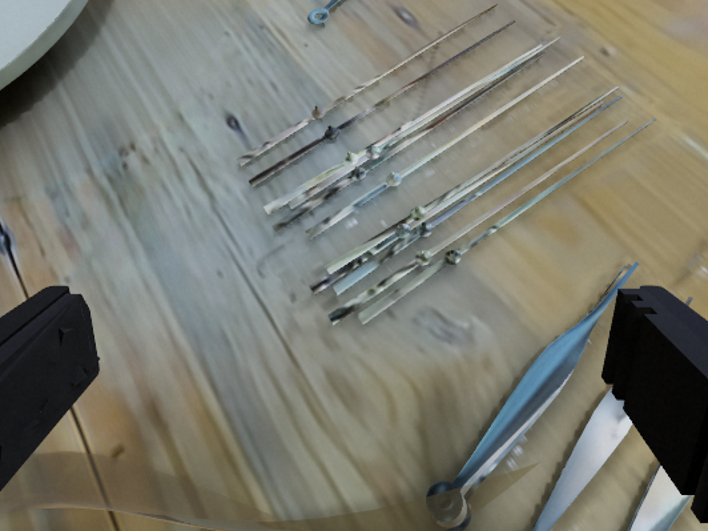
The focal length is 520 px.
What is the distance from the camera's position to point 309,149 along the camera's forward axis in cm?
21.6

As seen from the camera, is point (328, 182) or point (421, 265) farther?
point (328, 182)

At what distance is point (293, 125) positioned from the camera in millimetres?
223

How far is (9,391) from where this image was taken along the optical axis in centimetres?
6.6

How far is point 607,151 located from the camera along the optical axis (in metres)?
0.191

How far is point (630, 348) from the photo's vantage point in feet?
0.244

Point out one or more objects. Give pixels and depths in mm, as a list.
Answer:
- clear plastic sheet (127,495): 165 mm

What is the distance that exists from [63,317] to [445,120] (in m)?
0.169

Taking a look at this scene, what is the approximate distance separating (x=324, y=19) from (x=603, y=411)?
0.205 metres

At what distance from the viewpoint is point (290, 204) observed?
20.7 cm

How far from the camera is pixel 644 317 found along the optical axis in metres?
0.070

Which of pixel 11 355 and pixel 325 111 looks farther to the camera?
pixel 325 111

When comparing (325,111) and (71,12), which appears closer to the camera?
(325,111)

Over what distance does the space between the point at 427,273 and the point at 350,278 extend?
0.091 feet

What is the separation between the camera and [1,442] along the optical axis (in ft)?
0.212

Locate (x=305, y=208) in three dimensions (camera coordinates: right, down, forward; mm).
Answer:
(-19, -23, 205)

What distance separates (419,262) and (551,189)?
0.184 feet

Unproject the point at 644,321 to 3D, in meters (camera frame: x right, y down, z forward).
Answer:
(0.040, 0.008, 0.070)
